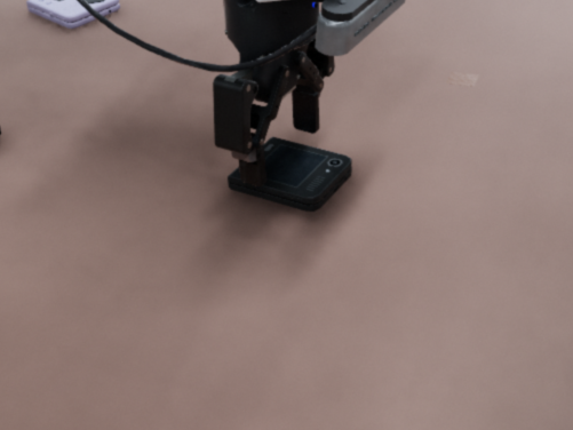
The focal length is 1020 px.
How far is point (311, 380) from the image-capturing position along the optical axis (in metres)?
0.673

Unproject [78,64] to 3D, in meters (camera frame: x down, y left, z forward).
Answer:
(-0.160, 0.221, 1.081)

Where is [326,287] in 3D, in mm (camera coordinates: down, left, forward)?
(54, -30, 752)

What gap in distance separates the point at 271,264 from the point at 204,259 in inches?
2.12

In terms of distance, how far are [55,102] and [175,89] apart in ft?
0.394

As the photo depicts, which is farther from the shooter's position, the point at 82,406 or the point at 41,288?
the point at 41,288

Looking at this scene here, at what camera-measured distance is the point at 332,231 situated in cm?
80.9

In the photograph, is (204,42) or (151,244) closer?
(151,244)

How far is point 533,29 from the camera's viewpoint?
1090 mm

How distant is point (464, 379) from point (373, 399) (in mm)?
63

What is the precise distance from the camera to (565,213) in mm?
812

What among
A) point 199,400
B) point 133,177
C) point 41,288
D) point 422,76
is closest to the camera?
point 199,400

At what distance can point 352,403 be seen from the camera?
2.147 feet

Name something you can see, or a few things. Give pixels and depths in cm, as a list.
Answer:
- small black gadget (308, 180): 84.3 cm

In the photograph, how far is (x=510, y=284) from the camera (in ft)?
2.439

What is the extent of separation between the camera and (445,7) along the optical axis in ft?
3.767

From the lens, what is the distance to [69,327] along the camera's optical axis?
73.1cm

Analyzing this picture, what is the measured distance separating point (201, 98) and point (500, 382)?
18.28 inches
